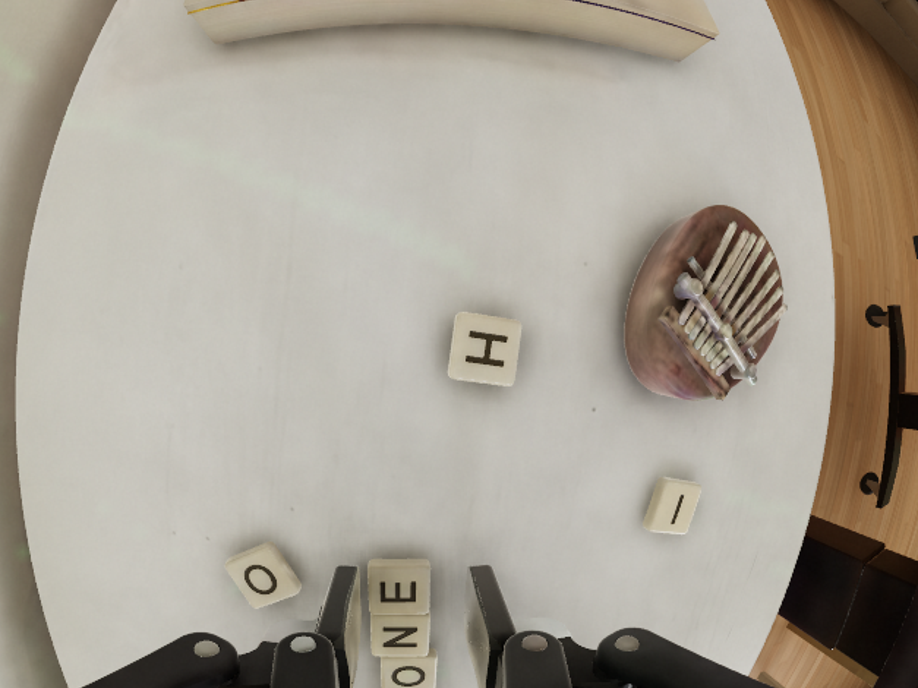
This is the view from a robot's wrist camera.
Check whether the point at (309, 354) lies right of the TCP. No
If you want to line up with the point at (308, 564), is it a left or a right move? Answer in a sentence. Compared with the jaws, the point at (308, 564) is off to the left.
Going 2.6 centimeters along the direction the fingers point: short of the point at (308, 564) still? No
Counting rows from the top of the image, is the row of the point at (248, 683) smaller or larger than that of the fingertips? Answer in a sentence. The row number is larger for the point at (248, 683).
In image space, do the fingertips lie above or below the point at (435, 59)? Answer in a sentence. In the shot, the fingertips are below the point at (435, 59).
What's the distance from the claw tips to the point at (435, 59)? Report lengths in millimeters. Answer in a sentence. Distance from the claw tips to the point at (435, 59) is estimated at 174 millimeters.
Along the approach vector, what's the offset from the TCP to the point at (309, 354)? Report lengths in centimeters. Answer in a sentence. To be level with the point at (309, 354), the gripper must still advance 1.0 centimeters.
